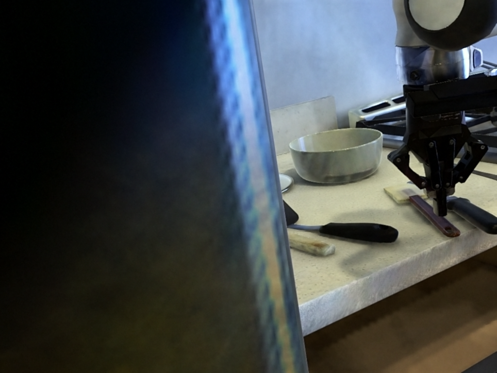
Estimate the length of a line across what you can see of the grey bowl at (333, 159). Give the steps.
Real span ≈ 16.7 cm
Edges: (292, 161), (382, 150)
Apparent span = √((382 − 292)² + (161 − 150)²) = 91 px
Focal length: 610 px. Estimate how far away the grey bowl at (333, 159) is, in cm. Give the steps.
Depth = focal length × real span ÷ apparent span = 610 × 16.7 ÷ 91 = 111.9 cm
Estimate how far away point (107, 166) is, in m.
0.326
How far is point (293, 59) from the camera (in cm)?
140.8
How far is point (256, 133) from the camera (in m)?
0.392
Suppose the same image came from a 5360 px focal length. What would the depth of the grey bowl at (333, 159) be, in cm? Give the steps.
Depth = focal length × real span ÷ apparent span = 5360 × 16.7 ÷ 91 = 983.6 cm
